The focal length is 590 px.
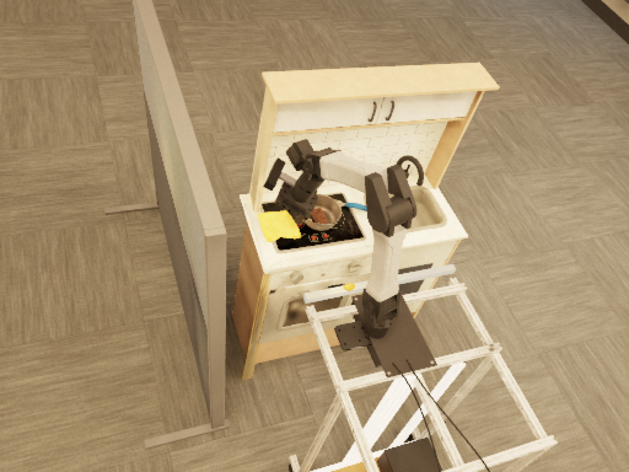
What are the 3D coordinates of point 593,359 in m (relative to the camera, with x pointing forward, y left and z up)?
(2.467, -1.170, -0.517)

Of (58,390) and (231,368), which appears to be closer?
(58,390)

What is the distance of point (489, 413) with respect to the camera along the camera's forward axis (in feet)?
7.258

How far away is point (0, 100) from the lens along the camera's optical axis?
2787 millimetres

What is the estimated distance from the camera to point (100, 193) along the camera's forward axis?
2538 mm

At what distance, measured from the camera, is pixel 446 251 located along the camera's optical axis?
1873mm

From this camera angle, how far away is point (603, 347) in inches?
99.17

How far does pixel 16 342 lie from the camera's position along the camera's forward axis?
6.704 ft

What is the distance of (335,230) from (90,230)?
1188 millimetres

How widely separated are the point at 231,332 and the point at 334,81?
1.126m

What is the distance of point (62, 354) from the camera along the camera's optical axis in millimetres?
2046

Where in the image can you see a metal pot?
(326,207)

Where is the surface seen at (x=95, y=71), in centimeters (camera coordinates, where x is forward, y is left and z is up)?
(304.9, 113.5, 84.9)

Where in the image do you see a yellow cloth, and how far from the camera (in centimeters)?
(274, 221), 169.7 centimeters

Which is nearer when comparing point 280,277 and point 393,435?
point 280,277

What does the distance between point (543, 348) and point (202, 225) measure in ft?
5.912

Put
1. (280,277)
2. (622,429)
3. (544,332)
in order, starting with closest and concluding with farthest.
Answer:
1. (280,277)
2. (622,429)
3. (544,332)

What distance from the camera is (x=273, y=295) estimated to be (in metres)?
1.722

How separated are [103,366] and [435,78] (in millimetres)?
1450
